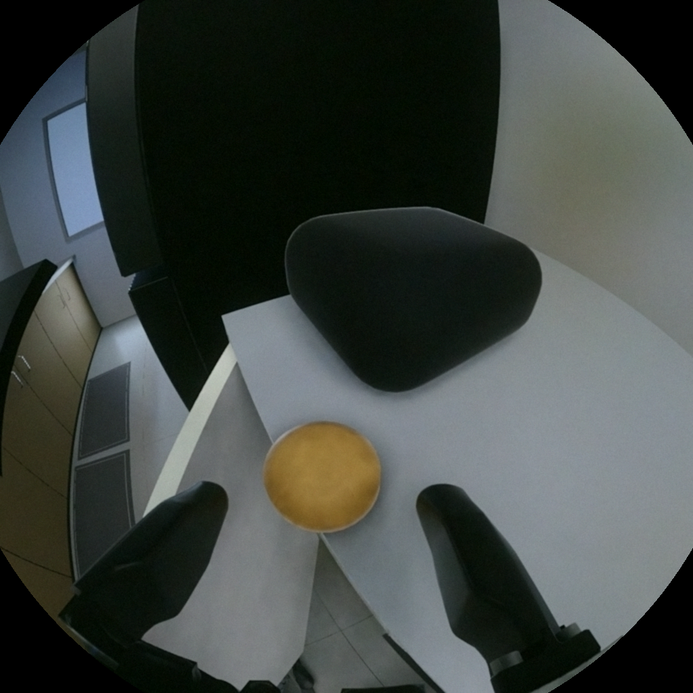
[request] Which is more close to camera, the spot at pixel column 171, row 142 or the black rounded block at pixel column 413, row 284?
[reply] black rounded block at pixel column 413, row 284
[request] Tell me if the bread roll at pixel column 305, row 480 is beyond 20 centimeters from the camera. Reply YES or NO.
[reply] NO
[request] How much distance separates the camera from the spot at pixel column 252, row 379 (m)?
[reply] 0.191
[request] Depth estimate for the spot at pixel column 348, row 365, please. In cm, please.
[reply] 16.4
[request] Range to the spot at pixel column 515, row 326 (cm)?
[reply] 18.8
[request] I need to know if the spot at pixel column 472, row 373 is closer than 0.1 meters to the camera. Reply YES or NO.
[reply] NO
